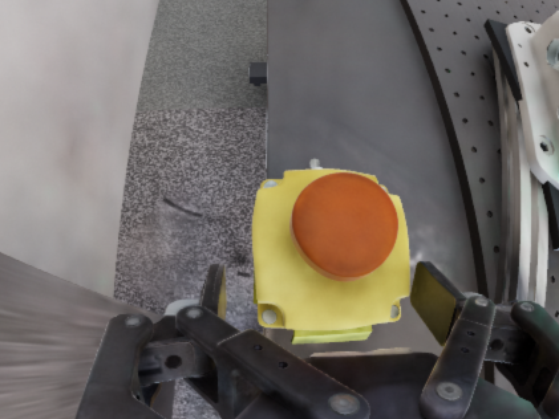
Question: Camera distance of the emergency stop button seen at [357, 275]? Tell me briefly.
Answer: I'd estimate 127 millimeters.

Question: Depth estimate for the spot at pixel [170, 158], please. Tell me briefly.
Answer: Somewhere near 1069 millimeters.

Question: Checking: how far is the spot at pixel [240, 308] from my camera right now? Tell me briefly.
Answer: Roughly 934 millimeters.

Question: For this image, is the spot at pixel [525, 202] less than 430 millimeters away from the camera? (Y/N)
Answer: Y.

